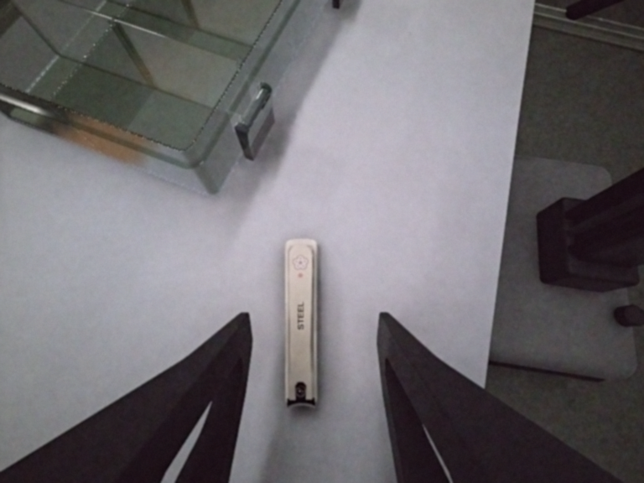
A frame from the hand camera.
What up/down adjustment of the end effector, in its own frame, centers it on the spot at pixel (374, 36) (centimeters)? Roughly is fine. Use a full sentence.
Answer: The vertical component of the spot at pixel (374, 36)'s offset from the gripper axis, in the wrist image, is 9 cm up.
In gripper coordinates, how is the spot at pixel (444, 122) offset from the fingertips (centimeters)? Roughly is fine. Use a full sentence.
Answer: Your fingertips get to the spot at pixel (444, 122) if you move the hand 7 cm to the right, 5 cm up and 10 cm forward.
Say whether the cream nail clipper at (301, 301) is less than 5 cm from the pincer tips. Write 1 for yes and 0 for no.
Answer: 1
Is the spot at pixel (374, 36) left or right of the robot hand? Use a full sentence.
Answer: Relative to my fingers, the spot at pixel (374, 36) is on my right.
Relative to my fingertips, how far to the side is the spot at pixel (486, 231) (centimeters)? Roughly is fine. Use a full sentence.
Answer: Relative to the jaws, the side-to-side position of the spot at pixel (486, 231) is 8 cm to the right.
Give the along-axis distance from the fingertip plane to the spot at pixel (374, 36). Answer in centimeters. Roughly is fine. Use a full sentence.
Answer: Along the tool axis, the spot at pixel (374, 36) sits beyond the tool tip by 15 cm.
